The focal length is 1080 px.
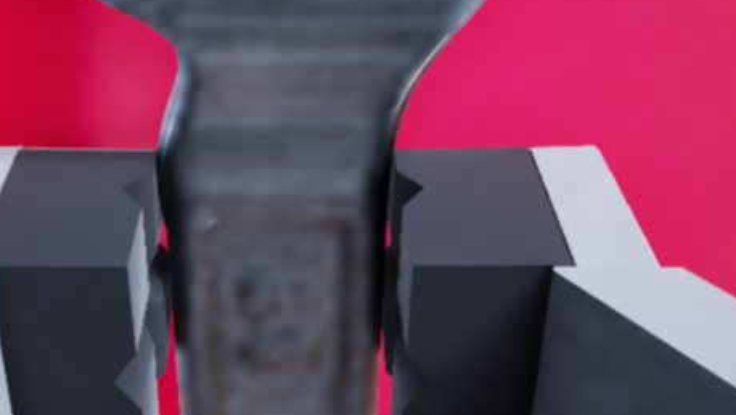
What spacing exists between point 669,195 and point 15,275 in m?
0.08

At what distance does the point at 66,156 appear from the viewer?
7.3 cm

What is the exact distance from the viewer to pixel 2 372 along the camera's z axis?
65mm

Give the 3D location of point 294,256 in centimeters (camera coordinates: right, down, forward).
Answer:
(-0.5, 0.4, 7.9)

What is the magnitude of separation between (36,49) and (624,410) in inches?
2.67

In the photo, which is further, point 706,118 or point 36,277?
point 706,118

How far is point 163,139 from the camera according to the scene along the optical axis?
0.07 metres

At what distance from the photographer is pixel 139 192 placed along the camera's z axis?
0.234 feet

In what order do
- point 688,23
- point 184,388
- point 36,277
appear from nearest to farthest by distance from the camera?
point 36,277 → point 184,388 → point 688,23

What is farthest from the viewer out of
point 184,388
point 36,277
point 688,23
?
point 688,23

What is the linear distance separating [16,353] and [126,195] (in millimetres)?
12

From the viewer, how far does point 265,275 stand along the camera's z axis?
0.08 metres

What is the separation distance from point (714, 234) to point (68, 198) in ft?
0.25

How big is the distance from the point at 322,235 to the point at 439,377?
0.01 meters

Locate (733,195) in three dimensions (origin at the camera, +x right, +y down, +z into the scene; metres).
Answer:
(0.038, -0.001, 0.117)

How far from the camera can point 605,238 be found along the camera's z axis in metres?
0.07

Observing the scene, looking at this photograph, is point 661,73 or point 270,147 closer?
point 270,147

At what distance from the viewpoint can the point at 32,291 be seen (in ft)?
0.21

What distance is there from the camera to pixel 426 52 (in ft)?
0.23

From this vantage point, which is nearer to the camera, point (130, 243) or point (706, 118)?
point (130, 243)

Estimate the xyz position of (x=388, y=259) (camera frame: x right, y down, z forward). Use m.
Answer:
(0.001, 0.004, 0.083)

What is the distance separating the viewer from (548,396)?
0.221 ft
